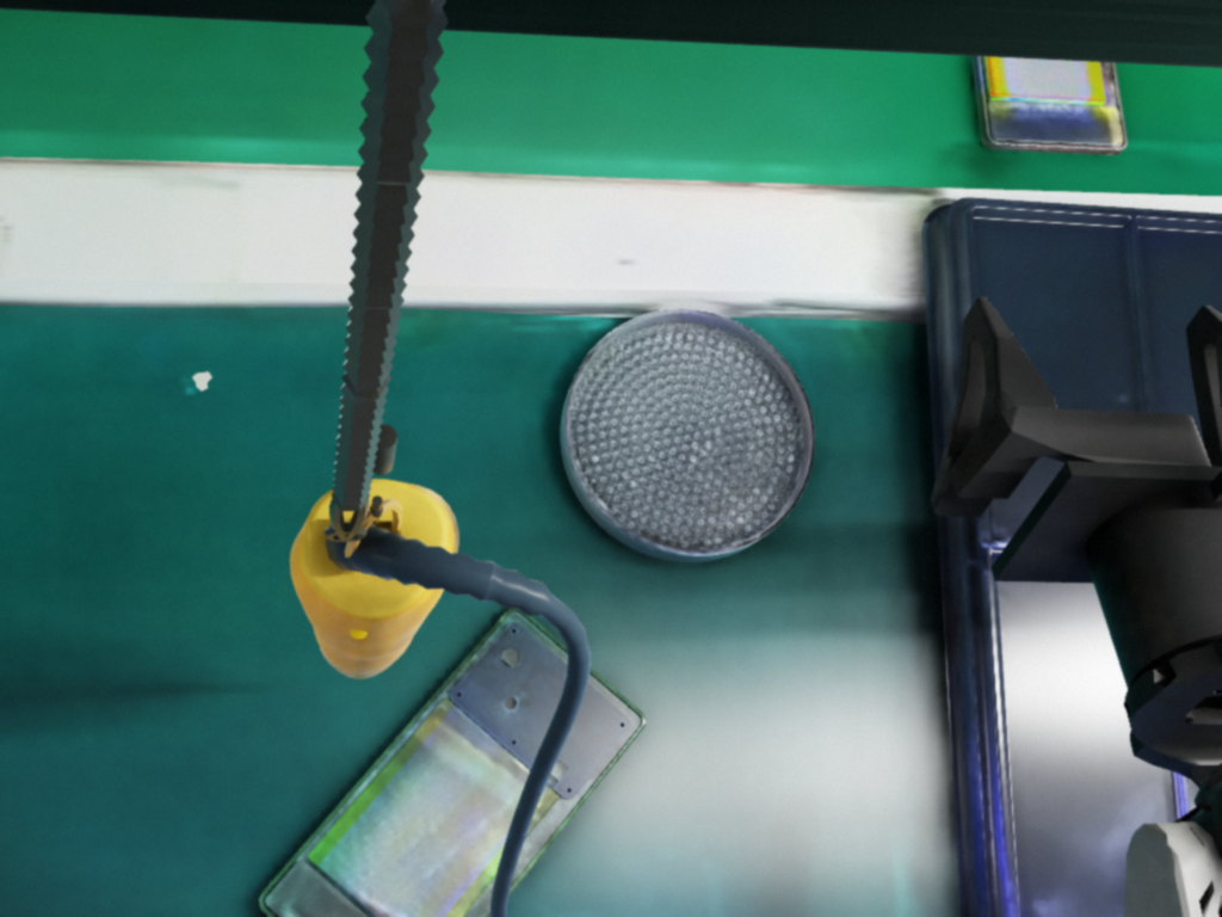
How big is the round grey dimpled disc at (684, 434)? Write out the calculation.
True size ≈ 12.0 cm
Endpoints: (595, 345), (776, 526)
Size in the image = √((776 − 595)² + (526 − 345)²) = 256 px
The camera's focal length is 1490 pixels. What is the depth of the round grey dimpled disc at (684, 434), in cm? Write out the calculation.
Depth = focal length × true size ÷ size in the image = 1490 × 12.0 ÷ 256 = 69.8 cm
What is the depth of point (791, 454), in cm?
70.4
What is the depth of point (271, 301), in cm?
68.6
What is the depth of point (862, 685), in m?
0.690
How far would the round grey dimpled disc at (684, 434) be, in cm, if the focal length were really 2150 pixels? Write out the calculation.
Depth = focal length × true size ÷ size in the image = 2150 × 12.0 ÷ 256 = 100.8 cm
